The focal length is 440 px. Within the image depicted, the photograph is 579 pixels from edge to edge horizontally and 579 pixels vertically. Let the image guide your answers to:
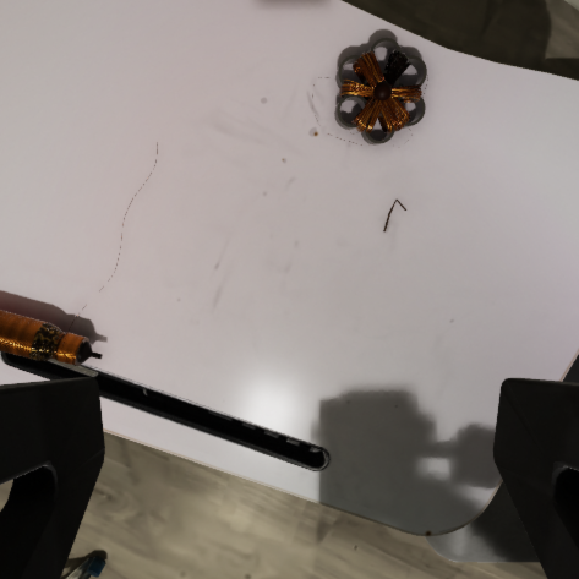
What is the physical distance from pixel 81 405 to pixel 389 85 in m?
0.292

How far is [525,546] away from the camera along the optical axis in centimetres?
49.1

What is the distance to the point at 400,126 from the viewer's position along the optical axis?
30.0cm

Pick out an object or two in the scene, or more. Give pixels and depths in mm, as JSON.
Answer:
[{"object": "copper-wound grey flower ring", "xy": [373, 91], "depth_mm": 293}]

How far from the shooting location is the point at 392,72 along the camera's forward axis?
29.1cm

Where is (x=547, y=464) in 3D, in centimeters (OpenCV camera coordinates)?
(3.3, 2.3, 5.7)

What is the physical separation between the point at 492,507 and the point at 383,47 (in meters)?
0.462

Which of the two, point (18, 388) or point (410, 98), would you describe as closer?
point (18, 388)

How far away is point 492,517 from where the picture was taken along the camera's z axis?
1.576 feet

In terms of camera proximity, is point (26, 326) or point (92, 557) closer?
point (26, 326)

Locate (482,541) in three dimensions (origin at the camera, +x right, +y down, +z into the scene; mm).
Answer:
(212, 276, 488)

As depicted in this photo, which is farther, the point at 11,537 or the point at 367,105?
the point at 367,105

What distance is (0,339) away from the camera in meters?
0.313

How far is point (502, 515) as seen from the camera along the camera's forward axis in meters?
0.480

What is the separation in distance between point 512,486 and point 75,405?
0.064 meters

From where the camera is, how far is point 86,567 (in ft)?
2.297

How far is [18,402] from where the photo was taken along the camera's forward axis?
0.156 ft

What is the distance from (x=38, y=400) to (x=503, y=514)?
21.73 inches
